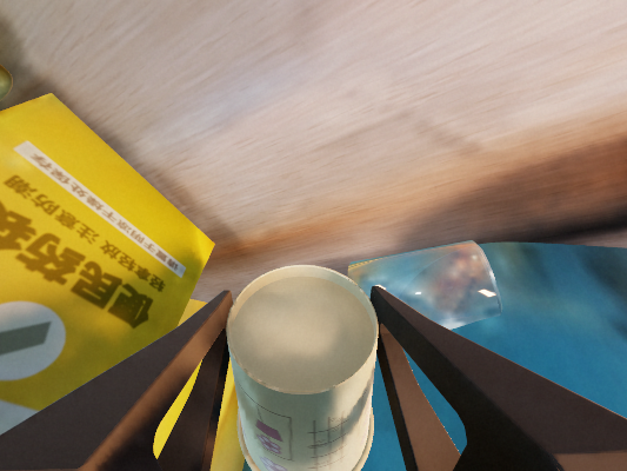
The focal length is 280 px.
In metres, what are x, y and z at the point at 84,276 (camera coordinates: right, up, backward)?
(-0.114, -0.020, -0.131)

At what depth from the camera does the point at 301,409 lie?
86 mm

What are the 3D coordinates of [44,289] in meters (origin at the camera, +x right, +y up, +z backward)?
(-0.119, -0.024, -0.116)

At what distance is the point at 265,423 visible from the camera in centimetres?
9.7

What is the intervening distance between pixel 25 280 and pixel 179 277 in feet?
0.262

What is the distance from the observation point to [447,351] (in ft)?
0.214

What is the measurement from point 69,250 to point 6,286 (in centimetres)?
2.8

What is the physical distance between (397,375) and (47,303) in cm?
14.7

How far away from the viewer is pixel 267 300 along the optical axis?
0.384ft

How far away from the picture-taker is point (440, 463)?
81 mm

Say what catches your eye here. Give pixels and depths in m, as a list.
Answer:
- cream paper cup [309,405]: 0.085 m

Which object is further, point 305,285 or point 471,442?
point 305,285

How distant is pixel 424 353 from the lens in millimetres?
72

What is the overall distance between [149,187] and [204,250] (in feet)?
0.193

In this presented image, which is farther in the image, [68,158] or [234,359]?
[68,158]

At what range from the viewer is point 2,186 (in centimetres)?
11.3

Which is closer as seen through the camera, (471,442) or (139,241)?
(471,442)

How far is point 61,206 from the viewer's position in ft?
0.433
